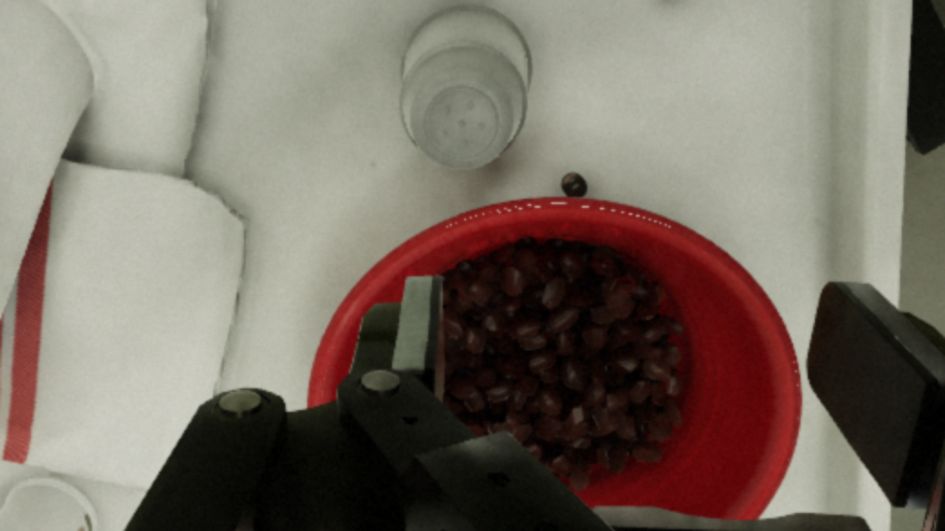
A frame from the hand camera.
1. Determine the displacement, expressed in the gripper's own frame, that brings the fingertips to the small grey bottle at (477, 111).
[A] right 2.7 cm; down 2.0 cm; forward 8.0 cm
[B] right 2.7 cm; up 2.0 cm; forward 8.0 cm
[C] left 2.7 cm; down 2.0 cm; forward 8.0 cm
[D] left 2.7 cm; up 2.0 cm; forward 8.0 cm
D
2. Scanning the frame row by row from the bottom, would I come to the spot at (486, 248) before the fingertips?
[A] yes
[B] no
B
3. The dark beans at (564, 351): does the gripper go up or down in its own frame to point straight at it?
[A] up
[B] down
B
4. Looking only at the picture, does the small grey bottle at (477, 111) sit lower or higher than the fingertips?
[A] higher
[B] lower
A
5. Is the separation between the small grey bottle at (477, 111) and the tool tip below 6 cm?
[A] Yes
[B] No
B
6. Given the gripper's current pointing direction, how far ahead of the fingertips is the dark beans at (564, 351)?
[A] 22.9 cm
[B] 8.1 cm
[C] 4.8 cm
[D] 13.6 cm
D
